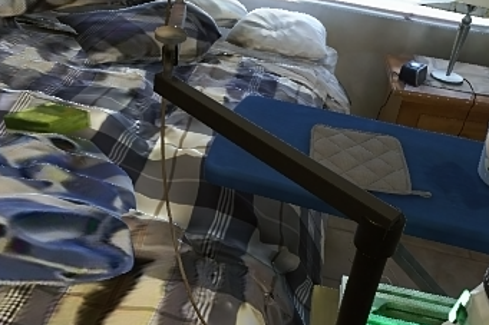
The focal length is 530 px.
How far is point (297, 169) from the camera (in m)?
0.52
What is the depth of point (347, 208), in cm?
49.3
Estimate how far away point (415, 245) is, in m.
2.28
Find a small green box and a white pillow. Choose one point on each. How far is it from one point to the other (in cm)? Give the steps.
Small green box: pixel (38, 115), depth ≈ 132.4 cm
White pillow: pixel (263, 37), depth ≈ 201.6 cm
Difference in the image plane ≈ 67.2 cm
Depth difference = 201.6 − 132.4 = 69.2 cm
Total distance = √(difference in the image plane² + depth difference²) = √(67.2² + 69.2²) = 96.5 cm
